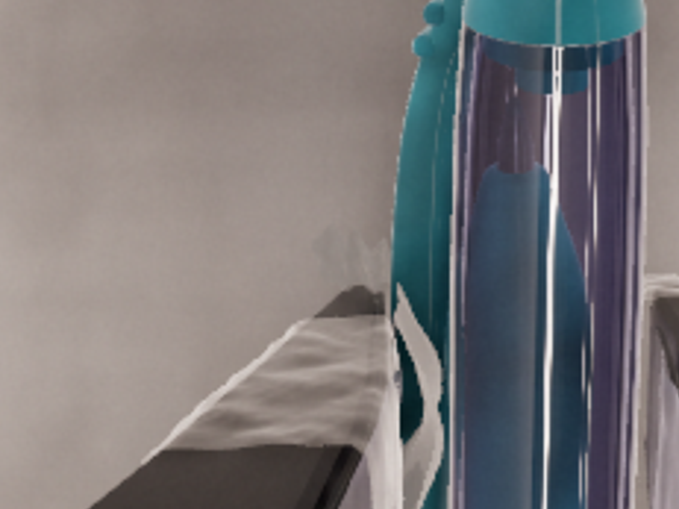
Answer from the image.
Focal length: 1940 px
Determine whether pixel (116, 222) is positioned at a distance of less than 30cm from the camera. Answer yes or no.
yes
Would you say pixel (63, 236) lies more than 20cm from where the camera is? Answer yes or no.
no
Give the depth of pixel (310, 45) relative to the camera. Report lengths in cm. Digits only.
15.1
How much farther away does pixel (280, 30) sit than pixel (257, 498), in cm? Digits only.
6.3
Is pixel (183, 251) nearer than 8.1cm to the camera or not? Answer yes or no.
no
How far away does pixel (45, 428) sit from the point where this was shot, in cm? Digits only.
16.5
